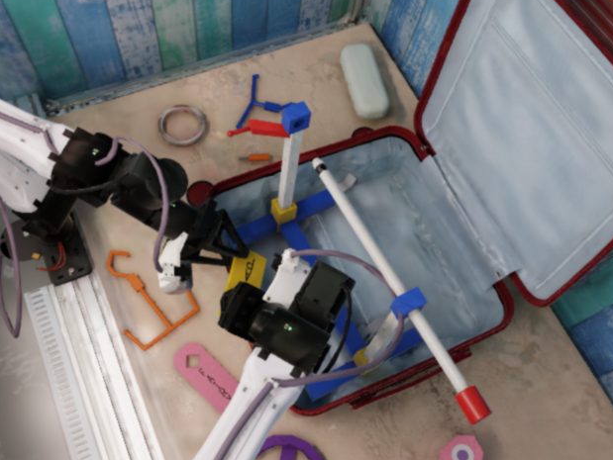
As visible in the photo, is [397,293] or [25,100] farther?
[25,100]

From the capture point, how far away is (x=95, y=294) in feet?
3.52

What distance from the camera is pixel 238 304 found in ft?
2.58

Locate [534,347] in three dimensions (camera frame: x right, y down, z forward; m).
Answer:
(0.413, 0.214, 1.092)

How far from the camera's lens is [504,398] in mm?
1049

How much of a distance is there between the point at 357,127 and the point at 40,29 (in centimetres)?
62.7

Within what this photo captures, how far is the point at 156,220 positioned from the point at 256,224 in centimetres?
27.6

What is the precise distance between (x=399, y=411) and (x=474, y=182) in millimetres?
416

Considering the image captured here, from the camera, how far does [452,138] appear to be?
108.1cm

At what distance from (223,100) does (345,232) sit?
0.39 metres

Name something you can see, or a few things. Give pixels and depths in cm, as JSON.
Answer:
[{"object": "light green glasses case", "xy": [364, 62], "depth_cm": 126.7}, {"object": "butterfly wings", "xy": [466, 458], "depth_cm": 93.9}, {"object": "rail", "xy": [470, 396], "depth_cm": 65.9}, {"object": "orange hanger", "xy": [137, 287], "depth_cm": 106.1}, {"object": "purple cradle", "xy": [288, 448], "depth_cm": 97.6}, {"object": "pink tag", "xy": [201, 377], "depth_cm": 101.0}]

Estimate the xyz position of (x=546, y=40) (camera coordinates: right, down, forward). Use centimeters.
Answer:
(32.4, -25.7, 80.9)

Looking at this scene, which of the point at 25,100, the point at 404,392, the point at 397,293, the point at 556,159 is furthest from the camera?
the point at 25,100

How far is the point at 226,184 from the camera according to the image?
104.5 centimetres

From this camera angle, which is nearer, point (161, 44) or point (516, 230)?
point (516, 230)

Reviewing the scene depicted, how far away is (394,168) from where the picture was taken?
46.93 inches

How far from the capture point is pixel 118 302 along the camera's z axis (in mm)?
1057

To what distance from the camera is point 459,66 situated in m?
1.00
